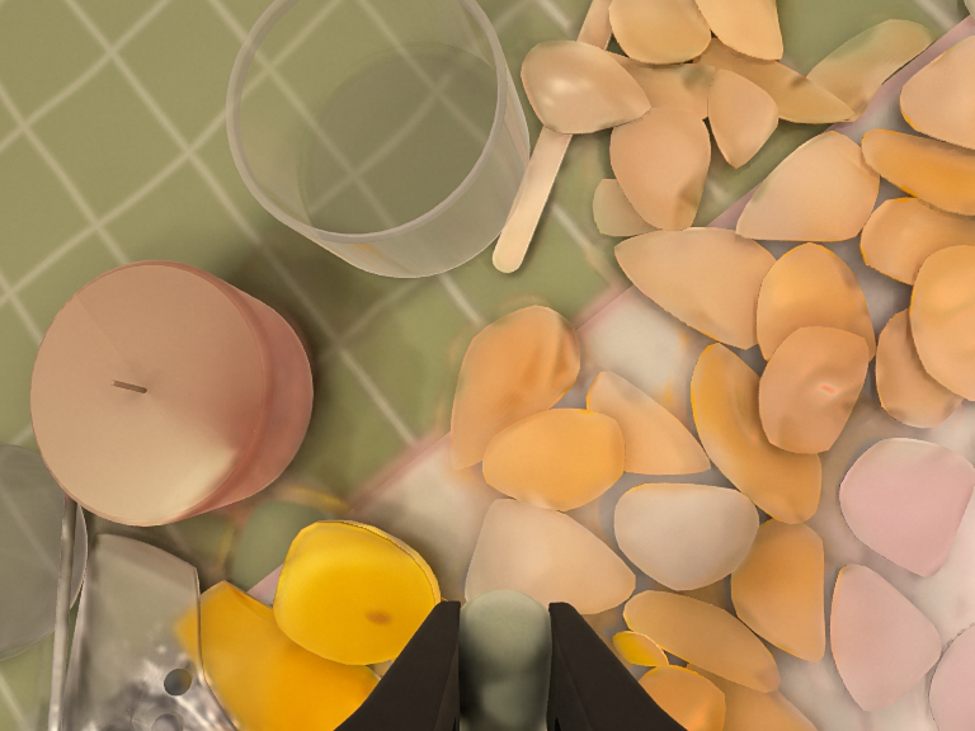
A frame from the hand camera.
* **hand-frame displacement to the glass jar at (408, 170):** 2.8 cm left, 3.9 cm up, 16.9 cm forward.
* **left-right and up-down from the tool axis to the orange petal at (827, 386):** 9.2 cm right, 1.2 cm down.
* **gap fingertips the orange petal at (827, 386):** 14.9 cm.
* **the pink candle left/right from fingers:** 8.3 cm left.
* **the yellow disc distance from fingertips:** 12.8 cm.
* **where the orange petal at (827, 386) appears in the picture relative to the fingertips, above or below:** Above.
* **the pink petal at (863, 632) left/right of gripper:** Right.
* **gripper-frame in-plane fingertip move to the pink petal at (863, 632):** 10.1 cm right, 7.3 cm down.
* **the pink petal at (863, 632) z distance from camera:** 21.8 cm.
